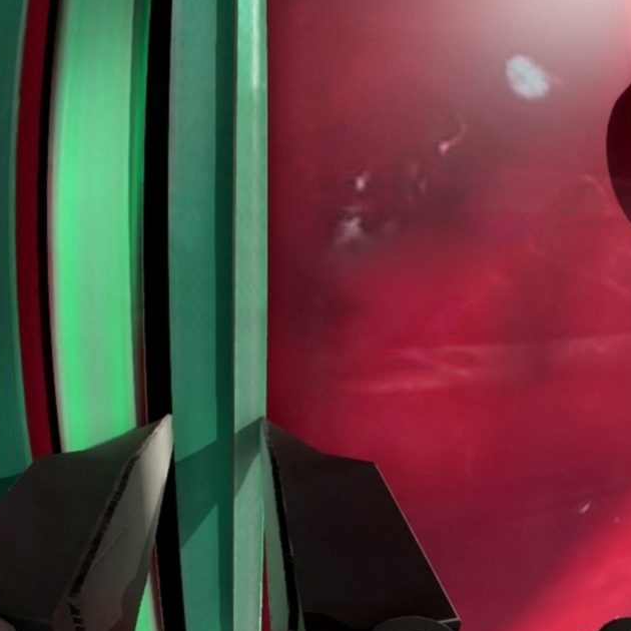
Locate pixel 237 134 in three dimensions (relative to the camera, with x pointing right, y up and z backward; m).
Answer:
(-0.012, 0.028, -0.074)

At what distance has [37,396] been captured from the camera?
0.316 feet

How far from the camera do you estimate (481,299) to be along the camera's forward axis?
0.351 feet

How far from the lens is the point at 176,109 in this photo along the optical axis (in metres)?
0.075

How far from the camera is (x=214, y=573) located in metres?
0.092

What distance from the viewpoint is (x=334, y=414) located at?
0.349 feet

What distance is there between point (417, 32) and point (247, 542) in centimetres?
10.9

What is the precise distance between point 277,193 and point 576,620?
0.164 meters

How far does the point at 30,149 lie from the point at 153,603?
10.8 centimetres

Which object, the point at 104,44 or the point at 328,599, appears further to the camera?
the point at 104,44

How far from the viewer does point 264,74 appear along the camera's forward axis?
7.7 centimetres

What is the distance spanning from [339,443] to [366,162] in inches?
2.34

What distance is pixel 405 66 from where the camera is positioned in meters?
0.096

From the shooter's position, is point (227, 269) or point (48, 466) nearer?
point (48, 466)

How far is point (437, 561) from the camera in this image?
118 millimetres

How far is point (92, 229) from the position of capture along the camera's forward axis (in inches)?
3.42

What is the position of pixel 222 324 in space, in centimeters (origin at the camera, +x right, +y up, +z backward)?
(-1.5, -0.1, -8.3)

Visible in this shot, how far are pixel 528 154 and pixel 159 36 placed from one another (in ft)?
0.274

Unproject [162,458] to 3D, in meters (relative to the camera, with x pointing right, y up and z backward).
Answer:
(-0.023, -0.022, -0.074)

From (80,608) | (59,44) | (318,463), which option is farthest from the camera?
(59,44)

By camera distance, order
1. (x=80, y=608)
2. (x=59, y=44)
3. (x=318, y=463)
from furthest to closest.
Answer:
(x=59, y=44)
(x=318, y=463)
(x=80, y=608)

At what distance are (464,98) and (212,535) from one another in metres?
0.103
